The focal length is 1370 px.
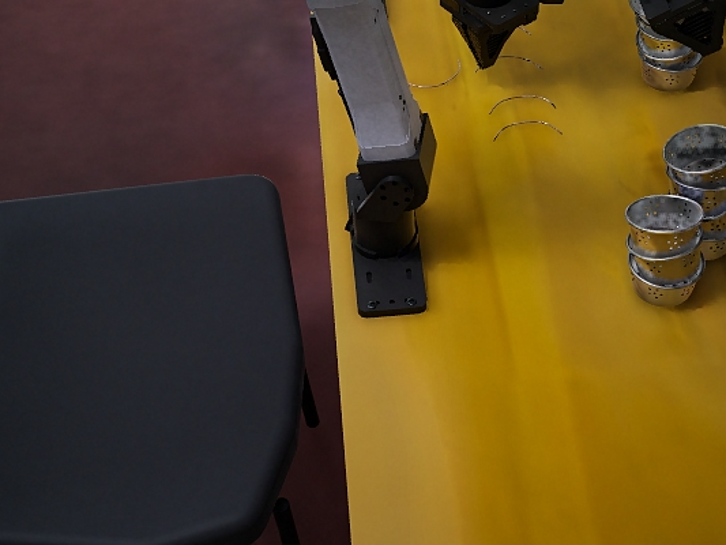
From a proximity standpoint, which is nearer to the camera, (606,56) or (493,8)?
(493,8)

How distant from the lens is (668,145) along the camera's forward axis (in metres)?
1.341

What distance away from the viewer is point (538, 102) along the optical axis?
156.1 cm

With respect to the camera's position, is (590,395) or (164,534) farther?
(164,534)

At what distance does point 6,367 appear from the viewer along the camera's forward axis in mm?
1719

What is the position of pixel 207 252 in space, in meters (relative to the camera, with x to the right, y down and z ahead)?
(-0.208, -0.026, 1.837)

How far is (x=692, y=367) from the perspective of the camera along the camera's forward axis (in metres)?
1.293

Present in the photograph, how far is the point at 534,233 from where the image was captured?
4.663 ft

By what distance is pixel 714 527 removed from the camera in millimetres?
1174

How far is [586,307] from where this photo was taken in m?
1.350

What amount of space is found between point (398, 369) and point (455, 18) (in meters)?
0.432

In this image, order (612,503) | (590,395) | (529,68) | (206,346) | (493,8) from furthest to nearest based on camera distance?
(206,346) → (529,68) → (493,8) → (590,395) → (612,503)

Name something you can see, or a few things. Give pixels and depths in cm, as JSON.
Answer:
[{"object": "perforated metal cup", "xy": [710, 157], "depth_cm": 136.3}]

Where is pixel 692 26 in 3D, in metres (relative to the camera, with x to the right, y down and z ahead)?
(0.272, -0.203, 1.123)

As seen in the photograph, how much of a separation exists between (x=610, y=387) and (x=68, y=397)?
0.717m

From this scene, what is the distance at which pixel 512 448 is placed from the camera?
1.240m

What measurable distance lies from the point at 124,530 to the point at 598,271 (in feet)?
1.998

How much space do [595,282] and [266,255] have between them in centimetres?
58.5
